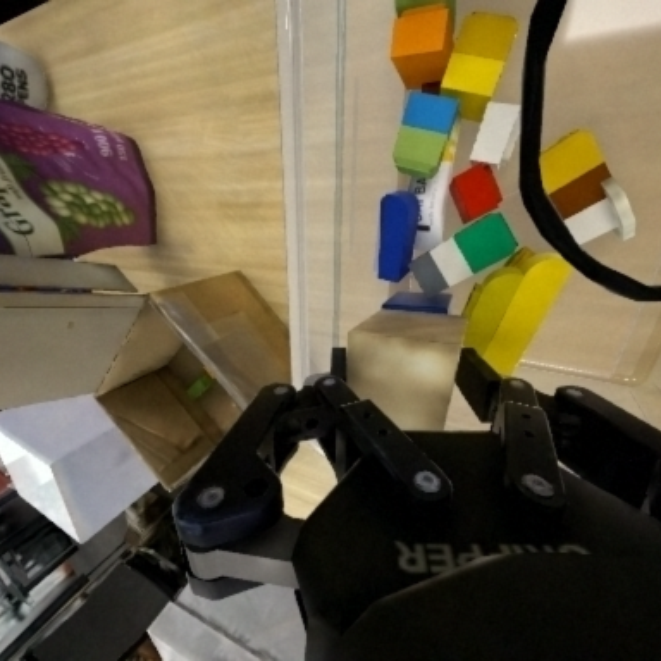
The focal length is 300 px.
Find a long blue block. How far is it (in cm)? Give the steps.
Location: (403, 222)
Edge pixels: (397, 282), (400, 189)
Span in the image = sqrt((400 - 397)**2 + (282 - 189)**2) = 93 px
Physical span ~ 6.8 cm
Depth = focal length * physical span / span in the image = 300 * 6.8 / 93 = 21.9 cm
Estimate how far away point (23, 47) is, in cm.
37.7
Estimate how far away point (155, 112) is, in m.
0.329
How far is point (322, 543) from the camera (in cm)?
6.1
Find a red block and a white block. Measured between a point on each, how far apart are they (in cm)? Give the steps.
Red block: pixel (479, 188), depth ~ 20.2 cm
White block: pixel (486, 147), depth ~ 19.3 cm
Offset across the image ~ 2.2 cm
Depth offset = 20.2 - 19.3 = 0.9 cm
Total distance = sqrt(offset across the image**2 + depth offset**2) = sqrt(2.2**2 + 0.9**2) = 2.4 cm
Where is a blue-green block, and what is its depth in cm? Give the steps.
Location: (438, 112)
Edge pixels: (399, 127), (447, 141)
Span in the image = sqrt((447 - 399)**2 + (141 - 127)**2) = 50 px
Physical span ~ 3.3 cm
Depth = focal length * physical span / span in the image = 300 * 3.3 / 50 = 19.8 cm
